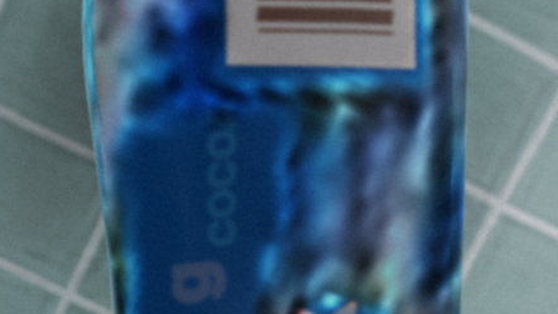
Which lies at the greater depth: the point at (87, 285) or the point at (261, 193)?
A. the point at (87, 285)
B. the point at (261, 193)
A.
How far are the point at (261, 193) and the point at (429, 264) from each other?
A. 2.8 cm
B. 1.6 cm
A.
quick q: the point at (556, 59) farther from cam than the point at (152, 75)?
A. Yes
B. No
A.
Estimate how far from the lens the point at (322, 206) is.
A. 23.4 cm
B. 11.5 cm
B.
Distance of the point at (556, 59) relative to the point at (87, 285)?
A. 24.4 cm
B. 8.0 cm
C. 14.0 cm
C.
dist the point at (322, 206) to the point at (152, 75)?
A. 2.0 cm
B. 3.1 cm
B.
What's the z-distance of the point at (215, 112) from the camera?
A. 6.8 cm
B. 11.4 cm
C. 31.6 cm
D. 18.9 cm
B.
